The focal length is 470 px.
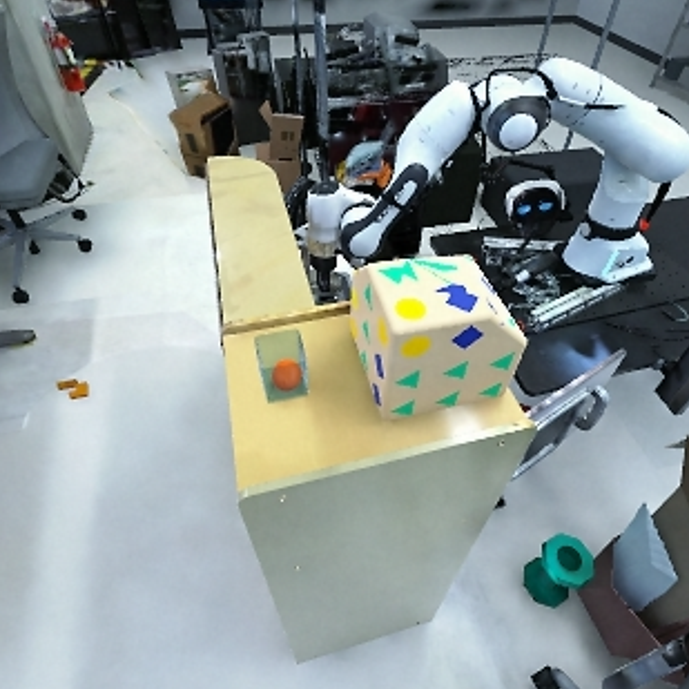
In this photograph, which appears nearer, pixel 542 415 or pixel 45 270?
pixel 542 415

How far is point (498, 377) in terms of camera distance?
60.8 cm

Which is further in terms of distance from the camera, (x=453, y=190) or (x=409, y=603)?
(x=453, y=190)

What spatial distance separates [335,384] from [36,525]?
4.604ft

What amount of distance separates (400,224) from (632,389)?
1.268 m

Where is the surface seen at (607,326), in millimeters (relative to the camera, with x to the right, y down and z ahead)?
(661, -50, 1157)

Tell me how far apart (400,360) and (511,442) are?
21.3cm

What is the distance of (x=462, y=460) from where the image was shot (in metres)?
0.624

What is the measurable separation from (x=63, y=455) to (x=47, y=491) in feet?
0.422

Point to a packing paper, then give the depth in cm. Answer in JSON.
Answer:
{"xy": [638, 569], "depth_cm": 114.6}

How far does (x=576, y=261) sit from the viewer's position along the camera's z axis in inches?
46.75

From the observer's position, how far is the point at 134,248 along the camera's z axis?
98.40 inches

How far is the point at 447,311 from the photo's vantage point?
0.512 meters

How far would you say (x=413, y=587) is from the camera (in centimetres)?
104.6

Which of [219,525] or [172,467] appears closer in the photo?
[219,525]

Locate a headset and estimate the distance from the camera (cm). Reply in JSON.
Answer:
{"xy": [531, 199], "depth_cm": 134.5}

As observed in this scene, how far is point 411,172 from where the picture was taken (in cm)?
94.8

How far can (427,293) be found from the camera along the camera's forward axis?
530 millimetres

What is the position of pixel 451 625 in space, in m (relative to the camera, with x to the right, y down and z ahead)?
(0.305, 0.780, 1.372)
